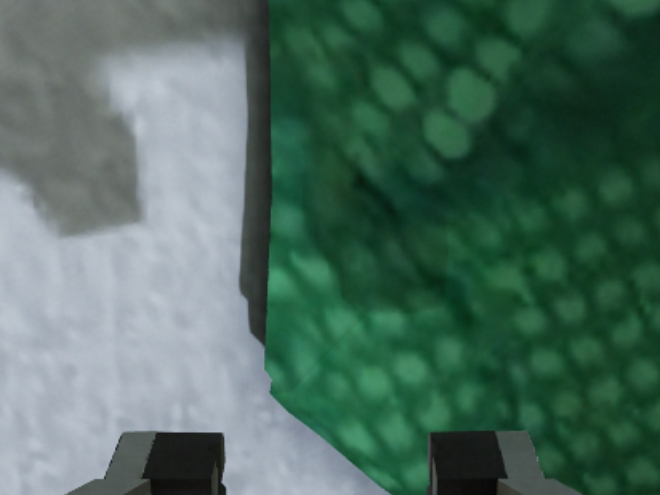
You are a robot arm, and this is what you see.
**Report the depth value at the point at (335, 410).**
211 millimetres.

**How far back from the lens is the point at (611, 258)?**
201 millimetres.

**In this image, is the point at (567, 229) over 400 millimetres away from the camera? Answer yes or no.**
No.

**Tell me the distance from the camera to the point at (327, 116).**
194 millimetres.

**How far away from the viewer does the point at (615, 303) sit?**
205 millimetres.

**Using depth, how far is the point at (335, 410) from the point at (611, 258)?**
54 millimetres.

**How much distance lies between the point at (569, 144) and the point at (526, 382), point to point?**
45 millimetres.

